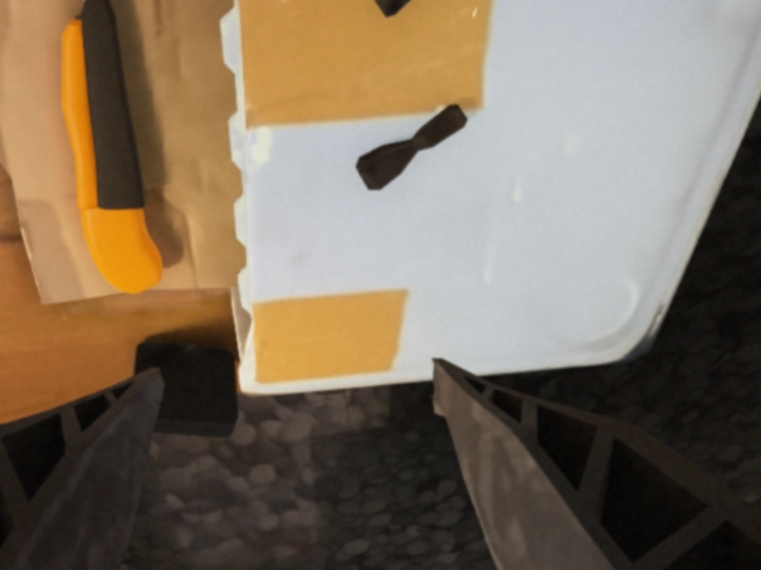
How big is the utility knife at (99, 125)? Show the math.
Actual size ≈ 13.1 cm
Opposite edges: (79, 20), (131, 292)
Size in the image = √((131 − 79)² + (292 − 20)²) = 277 px
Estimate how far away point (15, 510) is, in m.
0.068
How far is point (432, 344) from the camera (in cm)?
29.4
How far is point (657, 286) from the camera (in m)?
0.289
